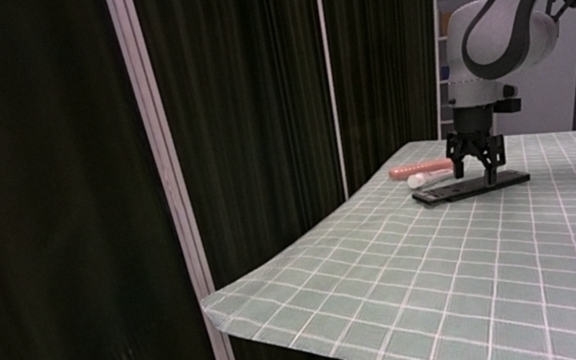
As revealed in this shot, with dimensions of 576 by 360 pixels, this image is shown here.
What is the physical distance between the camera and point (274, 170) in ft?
2.21

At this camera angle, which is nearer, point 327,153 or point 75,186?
point 75,186

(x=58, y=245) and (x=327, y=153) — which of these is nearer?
(x=58, y=245)

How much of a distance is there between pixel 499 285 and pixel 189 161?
448 mm

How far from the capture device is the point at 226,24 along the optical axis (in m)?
0.59

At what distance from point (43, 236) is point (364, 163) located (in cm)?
120.2

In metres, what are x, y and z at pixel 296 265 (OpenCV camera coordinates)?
(0.016, 0.130, 0.516)

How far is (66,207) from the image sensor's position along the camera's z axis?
40.4 cm

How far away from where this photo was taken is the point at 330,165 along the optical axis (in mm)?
835

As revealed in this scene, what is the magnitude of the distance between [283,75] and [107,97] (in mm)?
349

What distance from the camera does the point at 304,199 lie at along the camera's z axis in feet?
2.45

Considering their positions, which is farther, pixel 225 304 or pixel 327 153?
pixel 327 153

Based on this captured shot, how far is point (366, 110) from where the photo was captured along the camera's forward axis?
1.39 m

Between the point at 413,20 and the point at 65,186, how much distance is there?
1345mm

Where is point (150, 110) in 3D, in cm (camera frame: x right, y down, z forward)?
(-16.7, -8.5, 46.1)

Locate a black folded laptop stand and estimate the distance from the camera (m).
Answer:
(452, 191), 0.671 m

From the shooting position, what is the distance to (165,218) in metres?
0.48

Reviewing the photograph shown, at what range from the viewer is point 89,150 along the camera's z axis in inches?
16.44
